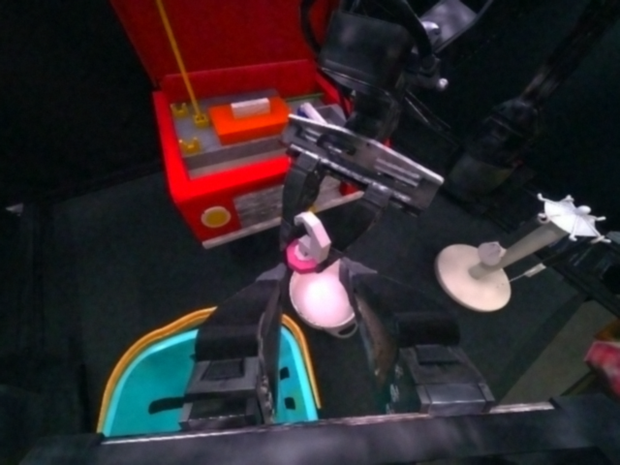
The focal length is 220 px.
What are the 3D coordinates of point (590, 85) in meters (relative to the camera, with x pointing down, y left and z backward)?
(-0.313, -0.599, -0.475)

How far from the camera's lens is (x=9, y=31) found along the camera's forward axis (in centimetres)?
31.9

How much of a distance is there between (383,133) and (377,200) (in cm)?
5.9

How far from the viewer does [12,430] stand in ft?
0.771

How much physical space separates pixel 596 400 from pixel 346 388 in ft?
1.060

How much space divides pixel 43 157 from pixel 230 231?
0.430 metres

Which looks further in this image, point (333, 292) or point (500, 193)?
point (500, 193)

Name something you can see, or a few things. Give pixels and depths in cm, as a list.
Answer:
- toy kitchen utensil (492, 258): 35.2 cm
- white utensil holder (478, 276): 41.1 cm
- thin rod (181, 68): 29.5 cm
- cover (248, 127): 32.5 cm
- pink ring (311, 266): 20.7 cm

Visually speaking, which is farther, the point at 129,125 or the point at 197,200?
the point at 129,125

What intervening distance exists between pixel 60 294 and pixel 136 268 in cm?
11.4

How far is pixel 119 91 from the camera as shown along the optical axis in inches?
16.80

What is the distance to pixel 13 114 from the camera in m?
0.375

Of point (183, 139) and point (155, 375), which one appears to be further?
point (183, 139)

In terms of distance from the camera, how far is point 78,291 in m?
0.379

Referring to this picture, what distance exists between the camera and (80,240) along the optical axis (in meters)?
0.433

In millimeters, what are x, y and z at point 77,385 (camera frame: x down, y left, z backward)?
(197, 300, -288)

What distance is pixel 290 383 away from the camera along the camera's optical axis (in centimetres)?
25.8

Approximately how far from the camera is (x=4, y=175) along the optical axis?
0.423 metres
